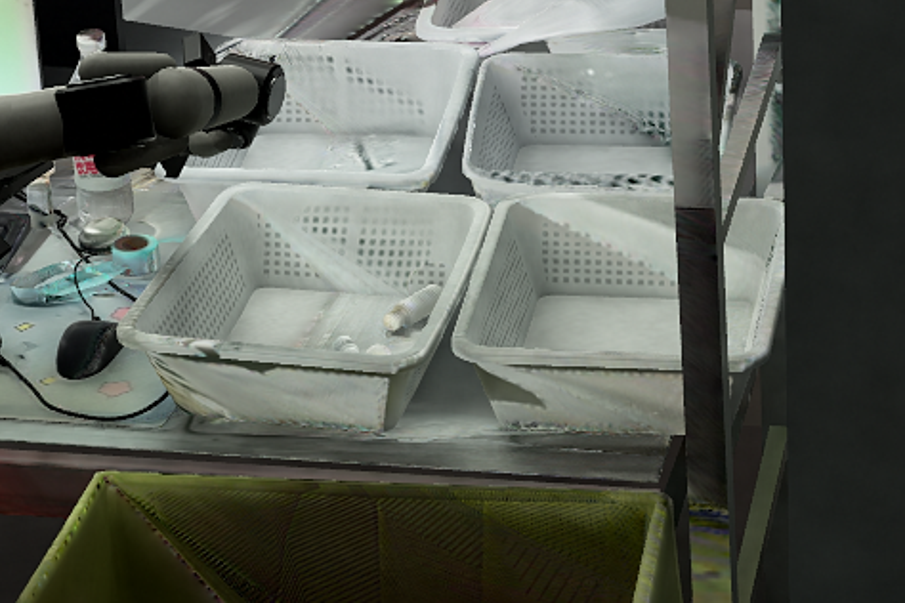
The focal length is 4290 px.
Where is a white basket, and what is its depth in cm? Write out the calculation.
Pixel: (289, 271)
Opposite edges: (145, 288), (451, 316)
Size in pixels = √((451 - 145)² + (316 - 288)²) = 307 px
True size ≈ 32.9 cm
Depth = focal length × true size / size in pixels = 4290 × 32.9 / 307 = 459.7 cm
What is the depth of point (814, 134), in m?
3.72
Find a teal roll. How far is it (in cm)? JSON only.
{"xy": [144, 250], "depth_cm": 470.4}
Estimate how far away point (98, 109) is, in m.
4.01
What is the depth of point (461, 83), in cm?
488.0
